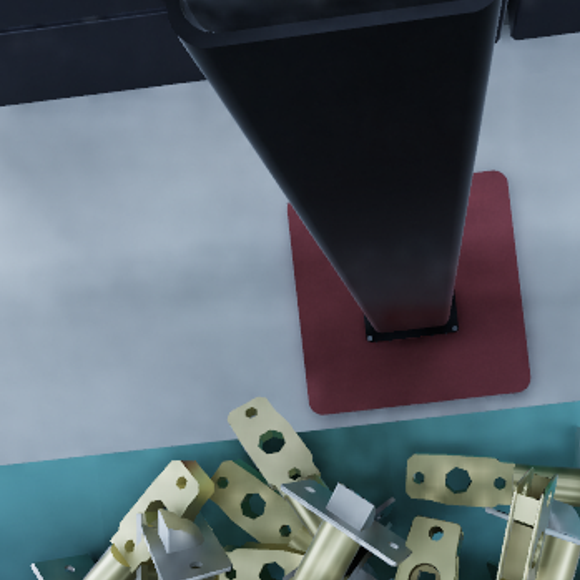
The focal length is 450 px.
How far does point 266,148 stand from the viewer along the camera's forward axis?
1.122 feet

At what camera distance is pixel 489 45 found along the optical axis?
0.258 m

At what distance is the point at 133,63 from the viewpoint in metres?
1.208

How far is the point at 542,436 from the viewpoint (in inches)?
7.70

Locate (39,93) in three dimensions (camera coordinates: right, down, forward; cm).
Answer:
(-47.8, -35.5, 131.3)

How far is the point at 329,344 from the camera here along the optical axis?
96.9cm

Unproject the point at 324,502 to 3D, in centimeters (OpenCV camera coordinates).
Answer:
(1.4, 9.1, 17.7)

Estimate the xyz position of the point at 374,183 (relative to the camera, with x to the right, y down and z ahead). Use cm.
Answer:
(7.3, -7.2, 37.8)

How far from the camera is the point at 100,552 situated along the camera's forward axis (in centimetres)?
25.0

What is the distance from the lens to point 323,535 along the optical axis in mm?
167

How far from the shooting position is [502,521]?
18.9 centimetres

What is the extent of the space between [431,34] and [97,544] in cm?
31.0

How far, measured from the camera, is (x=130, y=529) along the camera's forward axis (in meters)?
0.219
